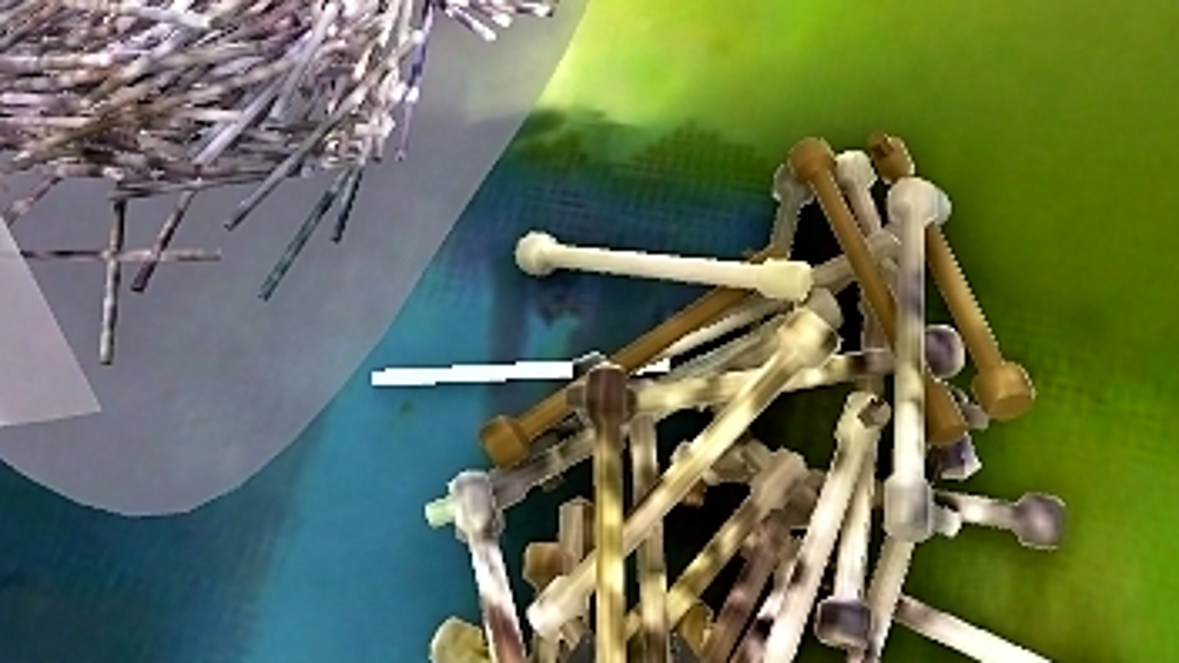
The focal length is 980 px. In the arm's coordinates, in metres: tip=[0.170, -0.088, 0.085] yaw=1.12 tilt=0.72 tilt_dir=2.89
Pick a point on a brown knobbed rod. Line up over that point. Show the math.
Brown knobbed rod: pixel (822, 162)
Where the gripper would land: (649, 656)
Offset right in the picture ≈ 0.044 m
Offset up in the picture ≈ 0.111 m
Picture right, in the arm's axes = (cos(yaw), sin(yaw)) = (cos(1.12), sin(1.12)) = (0.436, 0.900)
Picture up, in the arm's axes = (-sin(yaw), cos(yaw)) = (-0.900, 0.436)
Move = offset right · picture right + offset up · picture up = 0.044 · (0.436, 0.900) + 0.111 · (-0.900, 0.436) = (-0.081, 0.088) m
New position = tip + move = (0.170, -0.088) + (-0.081, 0.088) = (0.089, 0.000) m
Distance to move = √((-0.081)² + 0.088²) = 0.120 m
Lined up already (within 0.02 m)? 0.120 ≥ 0.02, so no
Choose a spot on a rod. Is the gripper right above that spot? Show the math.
Rod: pixel (604, 386)
Where the gripper would land: (649, 656)
Offset right in the picture ≈ -0.005 m
Offset up in the picture ≈ 0.047 m
Picture right, in the arm's axes = (cos(yaw), sin(yaw)) = (cos(1.12), sin(1.12)) = (0.436, 0.900)
Picture up, in the arm's axes = (-sin(yaw), cos(yaw)) = (-0.900, 0.436)
Move = offset right · picture right + offset up · picture up = -0.005 · (0.436, 0.900) + 0.047 · (-0.900, 0.436) = (-0.044, 0.016) m
New position = tip + move = (0.170, -0.088) + (-0.044, 0.016) = (0.126, -0.072) m
Distance to move = √((-0.044)² + 0.016²) = 0.047 m
Lined up (within 0.02 m)? 0.047 ≥ 0.02, so no
